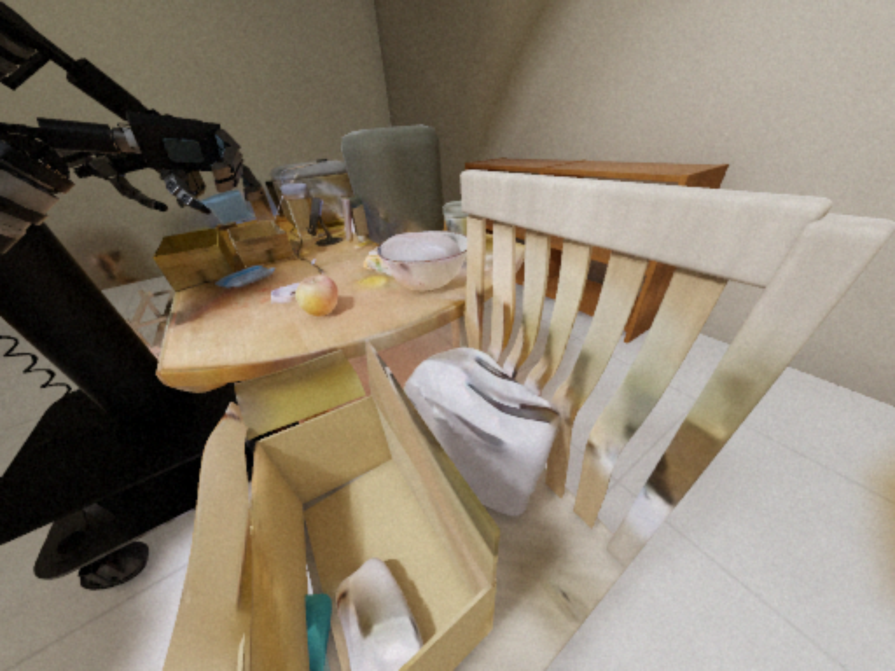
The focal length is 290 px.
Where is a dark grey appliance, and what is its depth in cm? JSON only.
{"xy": [388, 173], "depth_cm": 75.1}
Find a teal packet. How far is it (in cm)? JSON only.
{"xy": [322, 624], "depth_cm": 41.6}
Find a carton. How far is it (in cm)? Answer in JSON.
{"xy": [235, 575], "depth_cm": 31.1}
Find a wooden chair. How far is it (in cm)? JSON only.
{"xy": [778, 233], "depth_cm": 19.7}
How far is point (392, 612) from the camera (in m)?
0.39
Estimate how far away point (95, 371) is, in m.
0.72
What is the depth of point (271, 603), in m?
0.34
